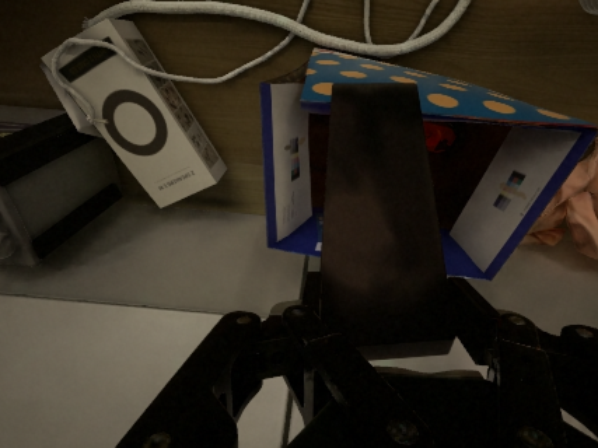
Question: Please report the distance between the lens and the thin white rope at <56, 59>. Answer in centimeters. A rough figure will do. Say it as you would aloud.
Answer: Forty-three centimetres

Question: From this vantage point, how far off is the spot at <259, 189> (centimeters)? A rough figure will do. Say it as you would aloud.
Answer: Fifty-seven centimetres

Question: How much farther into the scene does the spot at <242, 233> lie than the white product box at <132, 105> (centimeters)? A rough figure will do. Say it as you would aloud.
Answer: Ten centimetres

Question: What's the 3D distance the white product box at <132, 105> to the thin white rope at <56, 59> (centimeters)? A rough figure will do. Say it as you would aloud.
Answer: Ten centimetres

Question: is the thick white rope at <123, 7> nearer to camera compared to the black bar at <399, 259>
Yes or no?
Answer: No

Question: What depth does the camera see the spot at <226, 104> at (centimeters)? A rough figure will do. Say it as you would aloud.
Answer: Fifty centimetres

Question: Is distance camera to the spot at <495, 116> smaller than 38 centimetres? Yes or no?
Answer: Yes

